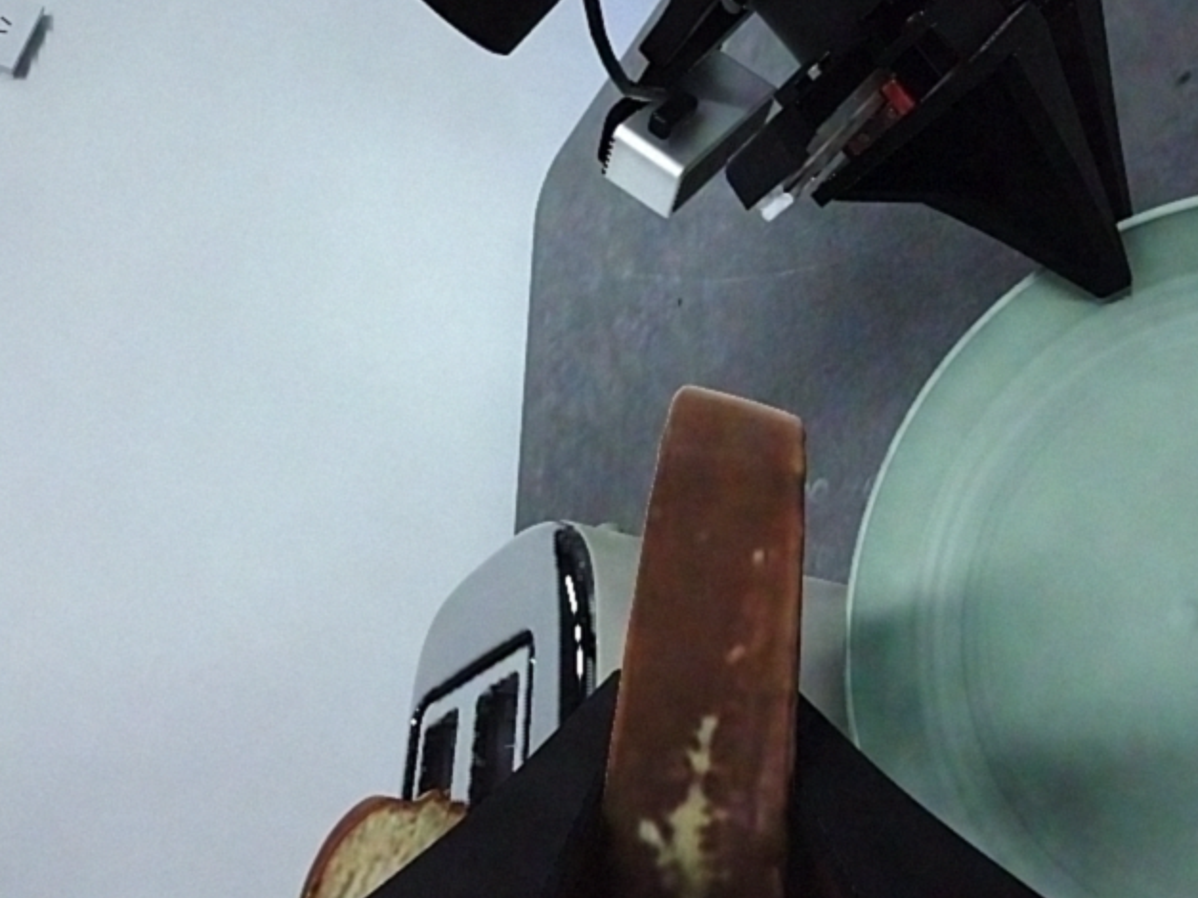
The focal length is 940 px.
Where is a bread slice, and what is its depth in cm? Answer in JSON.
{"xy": [732, 505], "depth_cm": 10.6}
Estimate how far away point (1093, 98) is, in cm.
23.4
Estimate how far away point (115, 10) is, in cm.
85.8
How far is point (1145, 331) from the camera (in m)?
0.254
